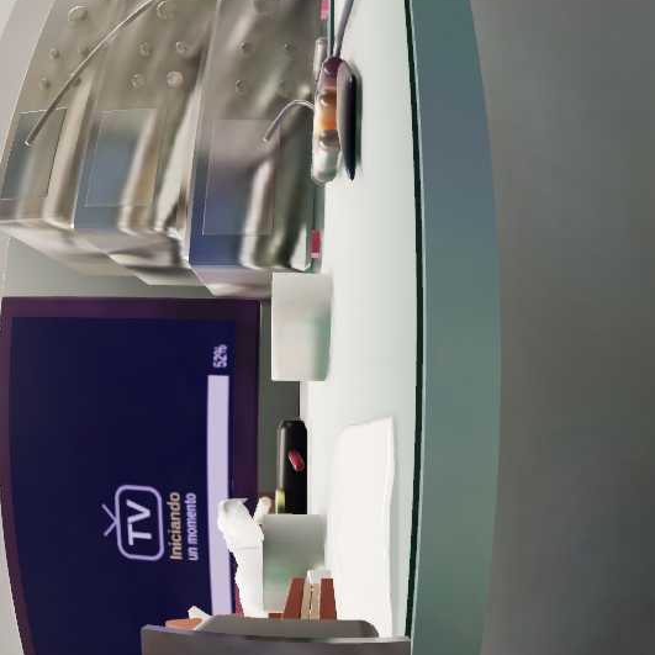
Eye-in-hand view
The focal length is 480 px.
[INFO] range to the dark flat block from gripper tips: 238 mm
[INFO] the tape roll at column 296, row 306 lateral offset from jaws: left 22 mm
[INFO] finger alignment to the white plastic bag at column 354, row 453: right 14 mm; up 28 mm
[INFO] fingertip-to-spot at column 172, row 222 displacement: left 167 mm; up 177 mm; forward 378 mm
